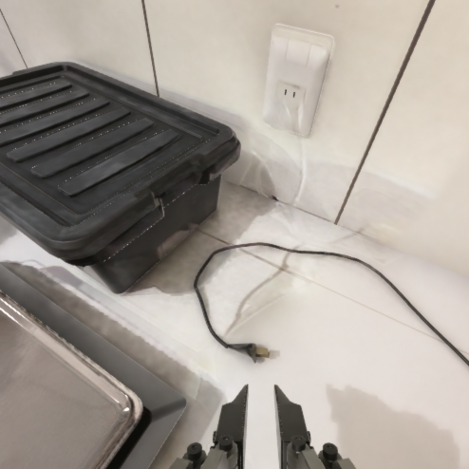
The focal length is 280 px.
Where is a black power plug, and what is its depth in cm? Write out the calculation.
Pixel: (250, 352)
Edge pixels: (231, 343), (265, 357)
Apparent size = sqrt((265 - 231)^2 + (357 - 343)^2) = 37 px
Real size ≈ 4.3 cm
Depth = focal length * real size / apparent size = 280 * 4.3 / 37 = 32.5 cm
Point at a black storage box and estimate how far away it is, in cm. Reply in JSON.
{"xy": [186, 212], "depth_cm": 40.7}
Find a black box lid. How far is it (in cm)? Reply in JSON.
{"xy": [108, 167], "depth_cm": 32.8}
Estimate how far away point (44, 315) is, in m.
0.283
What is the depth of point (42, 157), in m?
0.338
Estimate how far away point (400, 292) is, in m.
0.404
